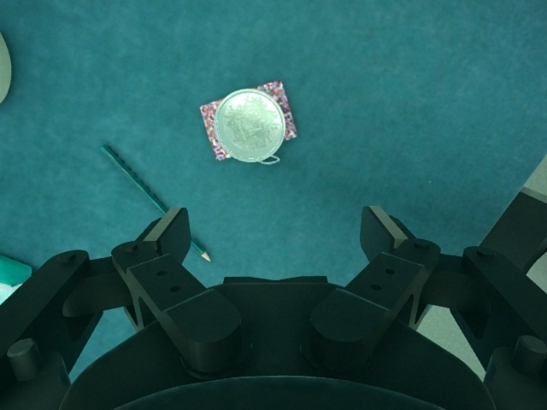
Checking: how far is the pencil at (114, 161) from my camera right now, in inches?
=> ~12.3 inches
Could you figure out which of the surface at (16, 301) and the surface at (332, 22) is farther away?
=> the surface at (332, 22)
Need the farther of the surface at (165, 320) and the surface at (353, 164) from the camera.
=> the surface at (353, 164)
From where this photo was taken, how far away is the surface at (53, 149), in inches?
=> ~12.5 inches
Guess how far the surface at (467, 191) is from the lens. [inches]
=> ~13.0 inches
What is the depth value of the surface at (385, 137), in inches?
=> ~12.1 inches
